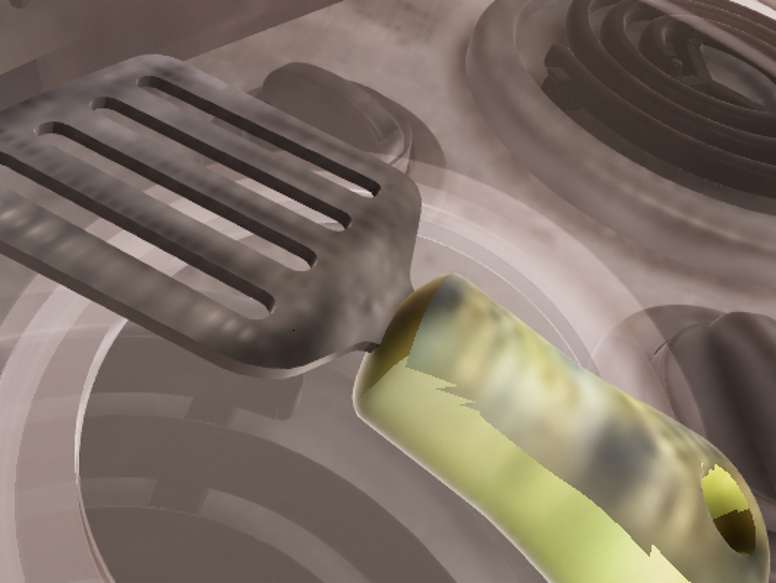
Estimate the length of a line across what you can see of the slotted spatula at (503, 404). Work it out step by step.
Physical size ≈ 8.7 cm
Edge pixels: (17, 103), (769, 569)
Size in the image = √((769 - 17)² + (569 - 103)²) = 885 px
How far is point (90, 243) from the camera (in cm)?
5.8
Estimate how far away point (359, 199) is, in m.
0.072
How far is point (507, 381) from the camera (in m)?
0.060
